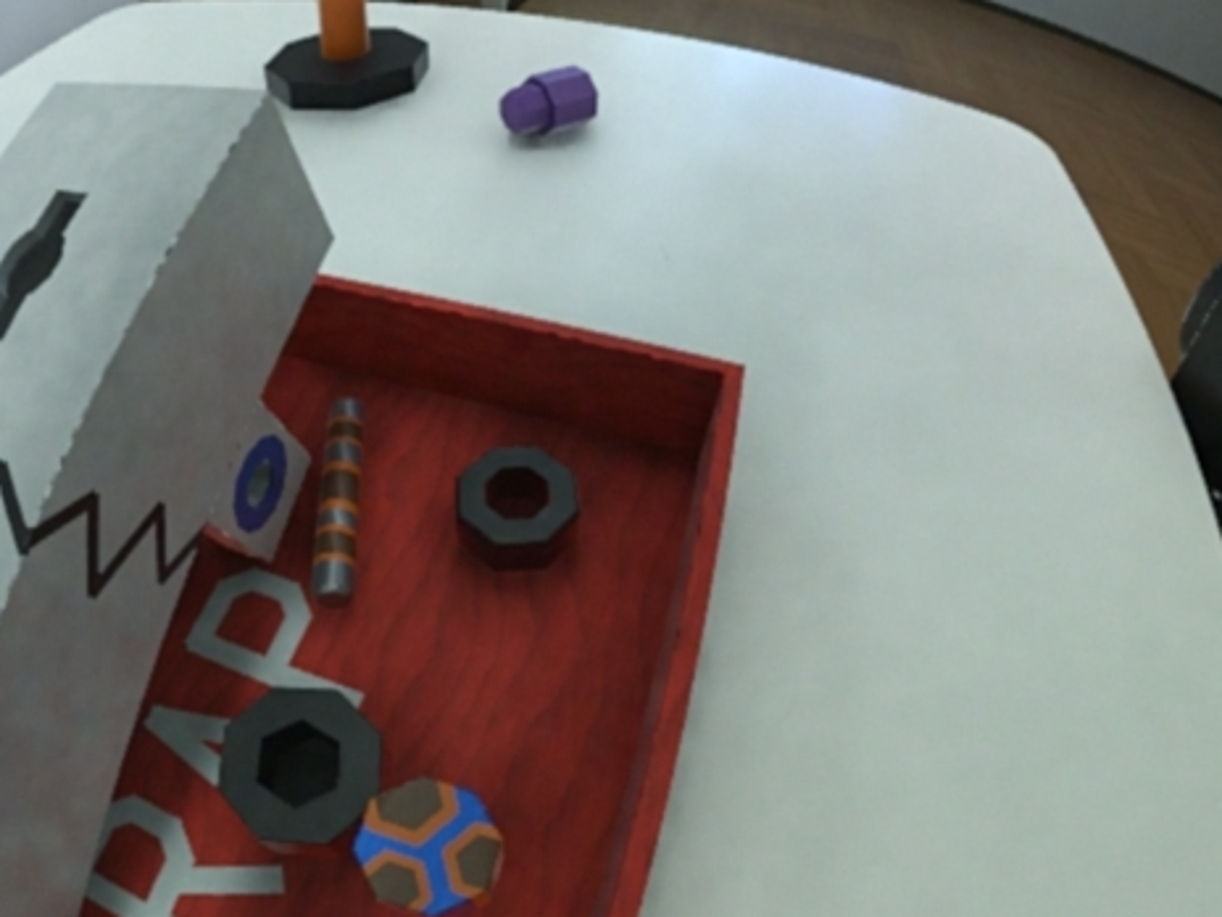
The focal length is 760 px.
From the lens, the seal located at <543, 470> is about 15.2 cm away.
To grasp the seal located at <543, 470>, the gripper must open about 2.4 cm.
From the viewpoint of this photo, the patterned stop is 7.3 cm away.
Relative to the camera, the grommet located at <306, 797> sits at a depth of 10.5 cm.
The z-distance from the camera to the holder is 29.6 cm.
